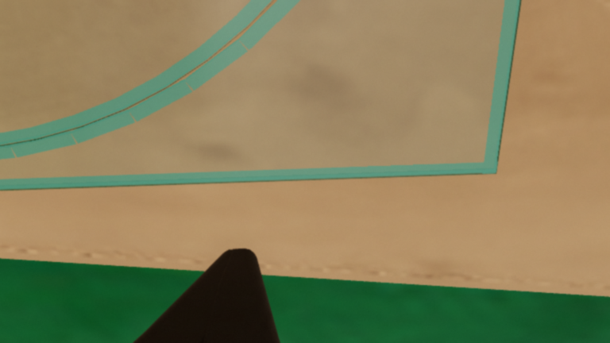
In this image, the depth of point column 344, row 275 is roughly 126 millimetres.
Point column 532, row 92 has a depth from the camera of 102 millimetres.
The range from the camera to point column 240, row 213 is 117 millimetres.
From the viewpoint of this photo, point column 342, row 183 is 113 millimetres away.
As the crow flies, point column 577, row 37 to point column 344, row 275 is 63 millimetres.
